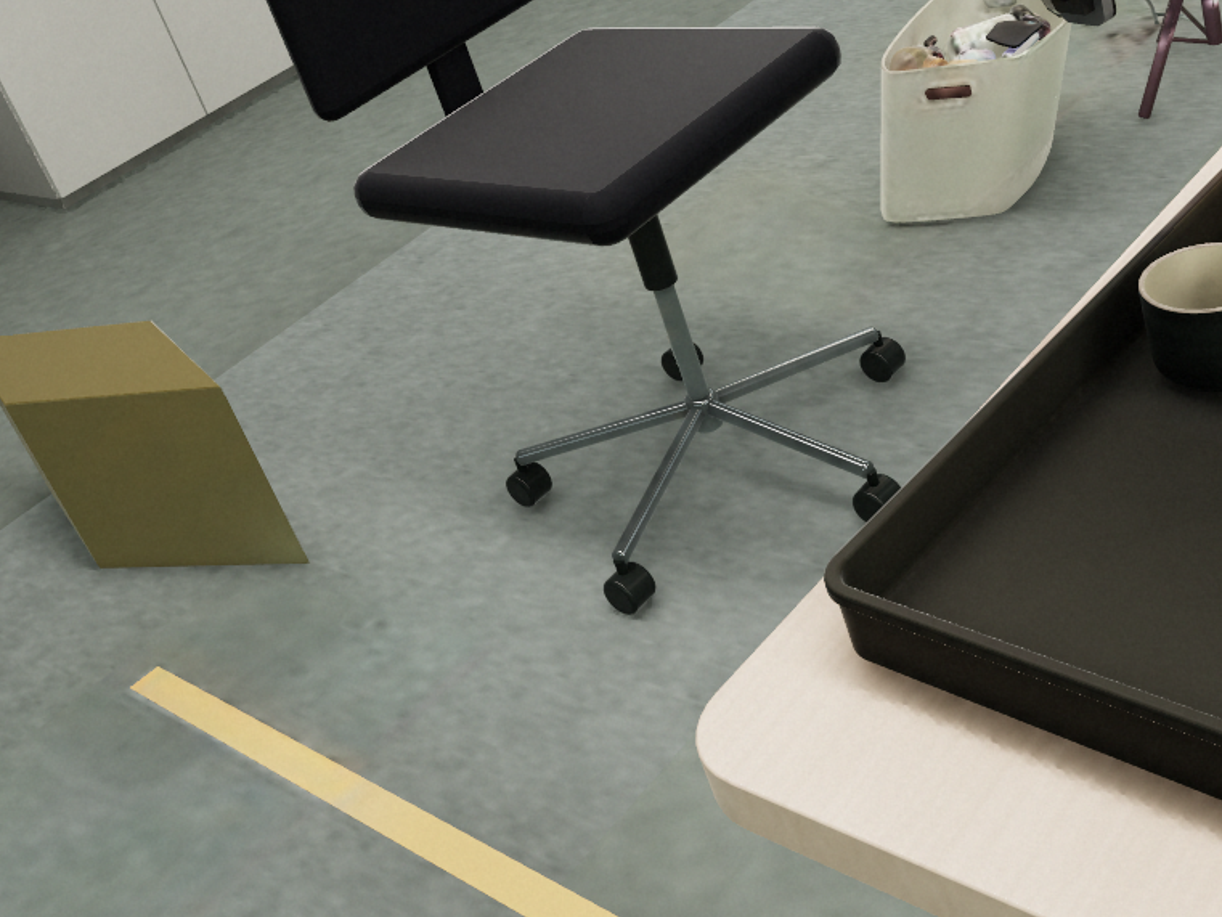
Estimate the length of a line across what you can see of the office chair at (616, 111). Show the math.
Real span ≈ 52.8 cm
Edge pixels: (390, 219), (795, 27)
Span in pixels = √((795 - 390)² + (219 - 27)²) = 448 px
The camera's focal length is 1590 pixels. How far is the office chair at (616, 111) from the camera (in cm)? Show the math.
Distance from the camera = focal length · real span / span in pixels = 1590 · 52.8 / 448 = 187.4 cm
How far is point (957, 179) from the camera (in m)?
2.455
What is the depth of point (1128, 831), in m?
0.495
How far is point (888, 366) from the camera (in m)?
2.152
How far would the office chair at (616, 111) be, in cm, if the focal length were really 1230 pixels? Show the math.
Distance from the camera = focal length · real span / span in pixels = 1230 · 52.8 / 448 = 145.0 cm
